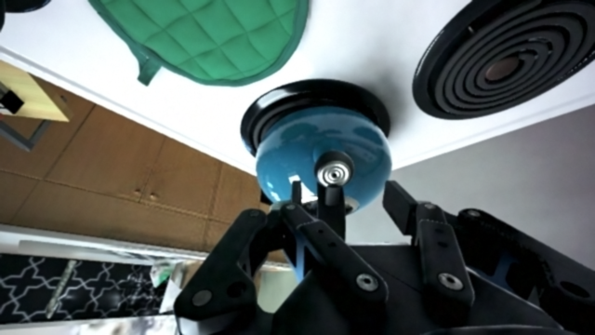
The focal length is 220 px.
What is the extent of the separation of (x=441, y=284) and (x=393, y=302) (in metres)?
0.015

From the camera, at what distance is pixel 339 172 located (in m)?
0.201

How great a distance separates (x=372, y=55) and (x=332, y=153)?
0.426ft

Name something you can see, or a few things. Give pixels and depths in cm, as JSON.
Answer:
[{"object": "coil stove burner", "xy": [532, 79], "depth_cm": 25.7}, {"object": "blue kettle", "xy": [326, 147], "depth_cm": 22.5}]

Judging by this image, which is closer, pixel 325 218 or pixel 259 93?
pixel 325 218

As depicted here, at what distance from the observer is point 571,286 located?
71mm

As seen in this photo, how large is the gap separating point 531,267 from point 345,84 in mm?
238

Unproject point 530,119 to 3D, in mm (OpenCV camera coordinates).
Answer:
(342, -70, 321)

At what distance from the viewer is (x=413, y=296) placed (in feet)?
0.222

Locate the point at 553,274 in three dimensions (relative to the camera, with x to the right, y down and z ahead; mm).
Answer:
(86, 36, 74)

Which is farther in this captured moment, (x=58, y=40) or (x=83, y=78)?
(x=83, y=78)

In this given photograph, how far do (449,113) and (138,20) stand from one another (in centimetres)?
38.5

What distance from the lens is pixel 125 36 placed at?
224 mm

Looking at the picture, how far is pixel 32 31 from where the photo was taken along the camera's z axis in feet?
0.729

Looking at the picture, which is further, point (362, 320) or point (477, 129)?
point (477, 129)

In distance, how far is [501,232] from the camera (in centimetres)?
9.5

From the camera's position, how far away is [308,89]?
277 mm

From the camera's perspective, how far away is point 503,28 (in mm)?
208
